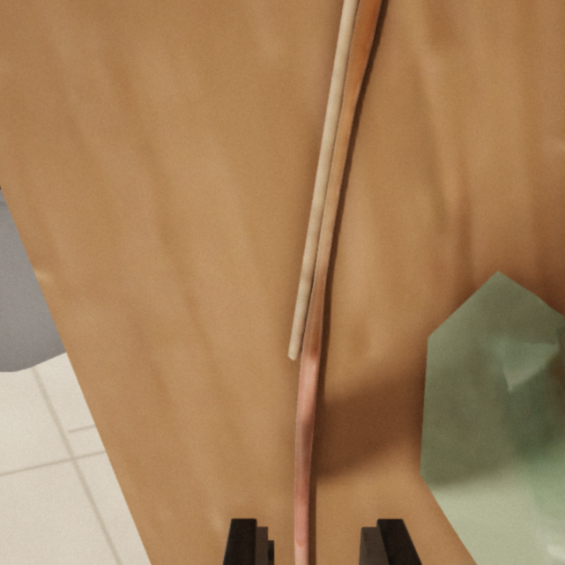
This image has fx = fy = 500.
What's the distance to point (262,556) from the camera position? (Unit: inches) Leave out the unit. 3.2
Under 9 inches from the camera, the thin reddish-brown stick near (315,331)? yes
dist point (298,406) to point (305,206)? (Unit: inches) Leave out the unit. 1.6
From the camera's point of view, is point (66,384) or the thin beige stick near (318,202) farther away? point (66,384)
